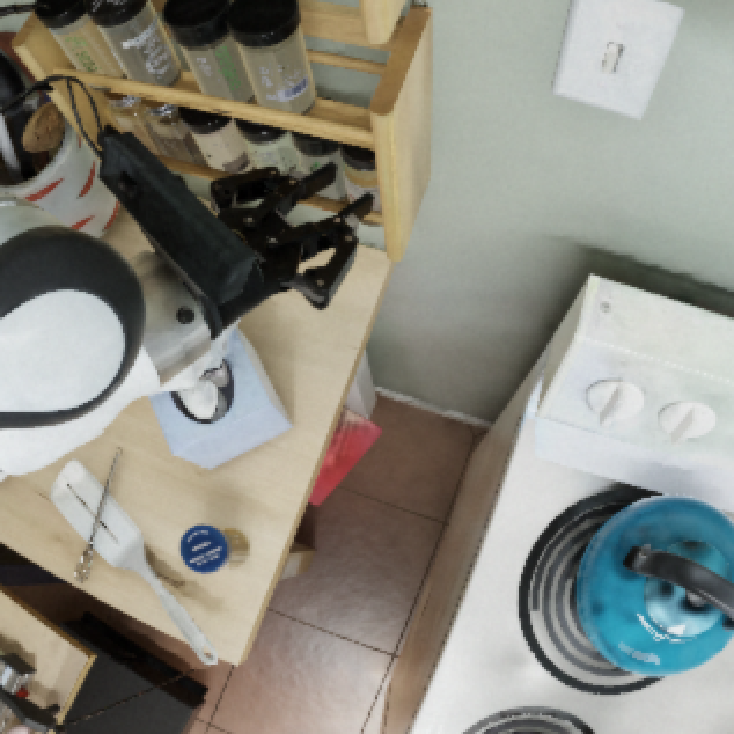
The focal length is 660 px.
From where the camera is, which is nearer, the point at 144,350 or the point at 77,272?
the point at 77,272

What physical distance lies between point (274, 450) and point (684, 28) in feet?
1.976

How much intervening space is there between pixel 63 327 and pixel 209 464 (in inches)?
18.89

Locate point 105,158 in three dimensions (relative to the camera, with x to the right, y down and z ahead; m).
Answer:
(-0.176, -0.137, 0.400)

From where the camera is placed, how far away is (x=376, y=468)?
5.471ft

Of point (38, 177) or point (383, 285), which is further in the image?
point (383, 285)

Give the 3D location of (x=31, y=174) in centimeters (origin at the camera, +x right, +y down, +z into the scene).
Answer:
(-40.9, -22.5, 70.3)

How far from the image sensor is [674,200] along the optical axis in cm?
51.2

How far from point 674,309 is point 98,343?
451 mm

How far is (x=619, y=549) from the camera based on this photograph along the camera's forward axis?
612mm

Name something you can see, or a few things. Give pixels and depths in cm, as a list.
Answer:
- blue kettle [619, 540]: 61.8 cm

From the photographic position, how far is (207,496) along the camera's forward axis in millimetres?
749

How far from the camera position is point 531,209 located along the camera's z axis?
0.615 metres

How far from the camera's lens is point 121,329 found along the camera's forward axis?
29.7 cm

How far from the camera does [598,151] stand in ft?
1.608

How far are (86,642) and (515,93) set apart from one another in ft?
4.941

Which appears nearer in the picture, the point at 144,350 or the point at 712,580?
the point at 144,350

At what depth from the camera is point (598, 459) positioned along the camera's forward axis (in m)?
0.727
